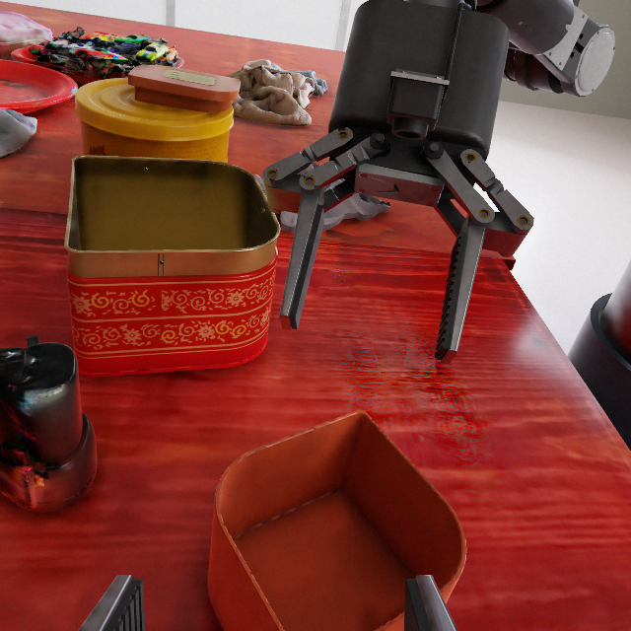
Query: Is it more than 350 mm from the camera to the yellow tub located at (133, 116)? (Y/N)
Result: Y
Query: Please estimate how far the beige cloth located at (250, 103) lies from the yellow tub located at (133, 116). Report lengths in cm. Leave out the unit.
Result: 37.1
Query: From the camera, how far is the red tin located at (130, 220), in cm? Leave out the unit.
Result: 46.9
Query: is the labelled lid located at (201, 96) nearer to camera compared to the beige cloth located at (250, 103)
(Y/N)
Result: Y
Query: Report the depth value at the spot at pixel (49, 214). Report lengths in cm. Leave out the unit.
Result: 53.7
